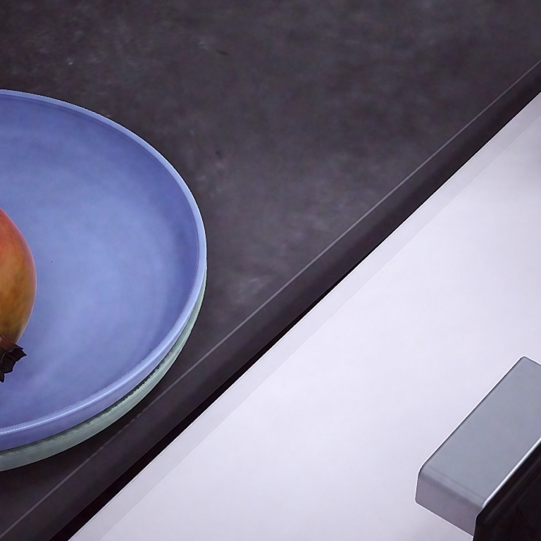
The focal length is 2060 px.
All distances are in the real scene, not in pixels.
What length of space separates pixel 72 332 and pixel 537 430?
0.216 metres

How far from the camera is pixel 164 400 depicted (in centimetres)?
76.9

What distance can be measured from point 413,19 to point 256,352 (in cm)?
20.0

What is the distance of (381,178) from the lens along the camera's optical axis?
0.855 meters

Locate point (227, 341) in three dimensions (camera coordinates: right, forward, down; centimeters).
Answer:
(-1.6, 79.0, 2.7)

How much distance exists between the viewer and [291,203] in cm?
84.3

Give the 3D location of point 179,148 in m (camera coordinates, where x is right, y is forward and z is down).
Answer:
(-0.038, 0.865, -0.051)

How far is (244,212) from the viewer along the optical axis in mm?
838

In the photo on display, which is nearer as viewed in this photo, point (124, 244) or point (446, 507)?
point (446, 507)

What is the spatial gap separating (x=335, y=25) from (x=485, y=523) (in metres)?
0.389

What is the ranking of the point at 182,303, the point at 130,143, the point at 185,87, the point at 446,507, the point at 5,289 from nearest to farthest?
the point at 446,507
the point at 5,289
the point at 182,303
the point at 130,143
the point at 185,87

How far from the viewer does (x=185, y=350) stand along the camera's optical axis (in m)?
0.782

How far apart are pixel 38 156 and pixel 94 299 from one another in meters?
0.082

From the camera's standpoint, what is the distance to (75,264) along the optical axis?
791mm

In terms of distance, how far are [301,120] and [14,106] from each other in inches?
5.01

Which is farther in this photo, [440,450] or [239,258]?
[239,258]

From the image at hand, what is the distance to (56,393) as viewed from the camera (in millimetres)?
740

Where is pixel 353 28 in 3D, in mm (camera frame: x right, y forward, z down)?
(38, 927, -109)

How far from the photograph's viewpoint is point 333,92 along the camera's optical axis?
89.4cm

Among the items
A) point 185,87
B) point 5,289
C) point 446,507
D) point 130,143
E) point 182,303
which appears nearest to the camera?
point 446,507

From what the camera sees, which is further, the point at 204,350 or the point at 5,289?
the point at 204,350

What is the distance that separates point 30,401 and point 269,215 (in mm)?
149

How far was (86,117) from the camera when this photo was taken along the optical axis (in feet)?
2.691
